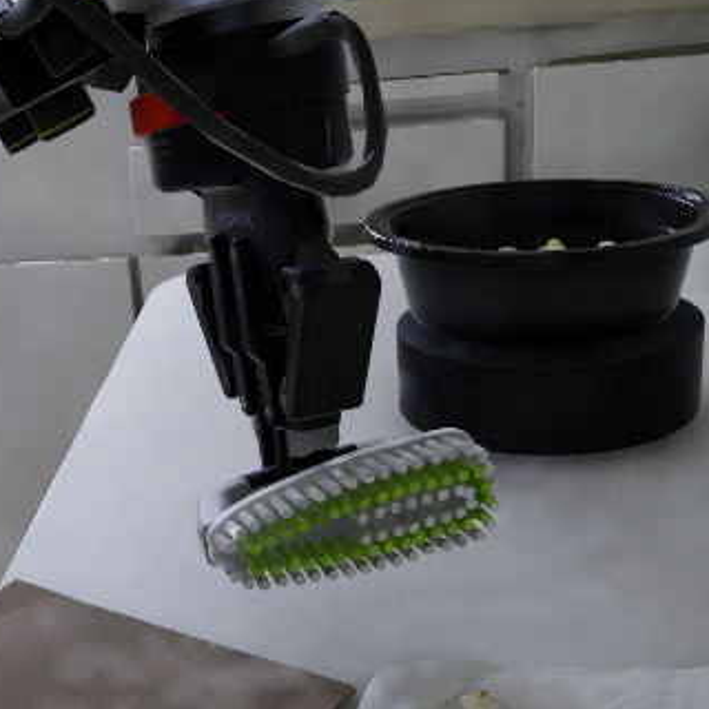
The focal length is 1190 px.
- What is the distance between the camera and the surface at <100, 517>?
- About 54.3 centimetres
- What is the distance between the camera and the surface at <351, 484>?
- About 39.8 centimetres
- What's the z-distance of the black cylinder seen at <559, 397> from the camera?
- About 57.4 centimetres
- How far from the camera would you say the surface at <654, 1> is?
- About 129.7 centimetres
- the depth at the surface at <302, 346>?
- About 39.1 centimetres
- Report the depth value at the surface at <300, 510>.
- About 41.0 centimetres
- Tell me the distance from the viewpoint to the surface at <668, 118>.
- About 136.4 centimetres
